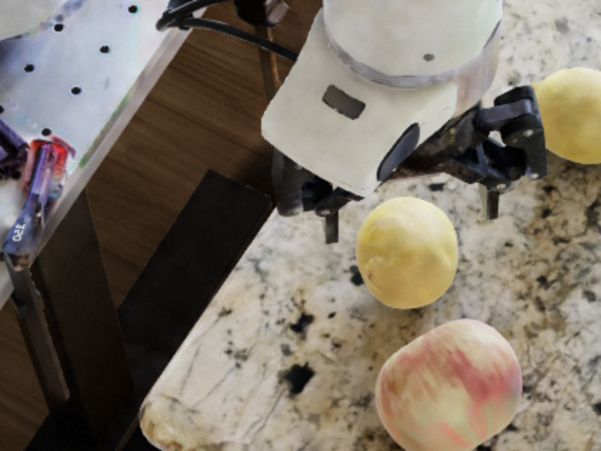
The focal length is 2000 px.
[INFO] closer to viewer point (117, 237) vs point (547, 416): Point (547, 416).
[INFO] camera distance point (246, 204) minus point (453, 306): 3.1 ft.
[INFO] closest between point (580, 36) and point (267, 82): Point (580, 36).
[INFO] point (267, 82) → point (547, 416) length: 1.6 ft.
[INFO] estimated depth of point (463, 196): 4.1 ft.
[INFO] straight-line distance point (580, 36) to point (463, 196): 0.5 ft.
